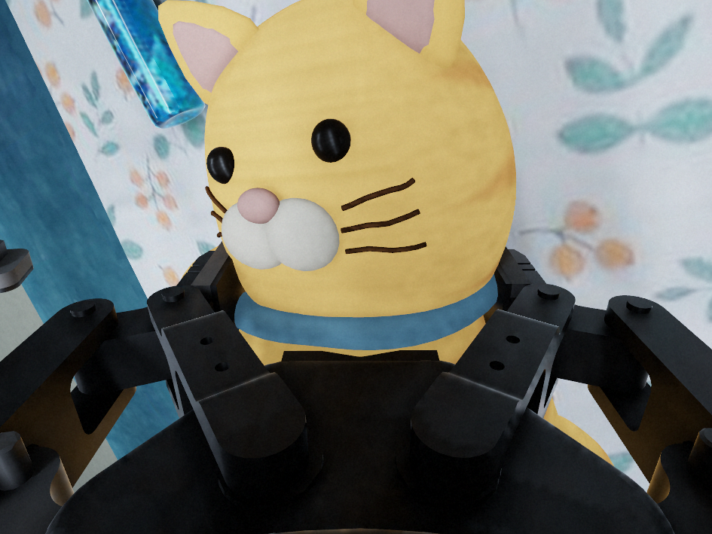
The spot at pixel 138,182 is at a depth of 17 inches.
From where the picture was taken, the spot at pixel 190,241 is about 17 inches away.
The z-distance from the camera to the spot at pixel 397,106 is 4 inches.
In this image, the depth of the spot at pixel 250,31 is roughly 5 inches.
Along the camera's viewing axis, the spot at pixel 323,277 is 4 inches out.
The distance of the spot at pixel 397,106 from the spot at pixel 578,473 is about 3 inches.
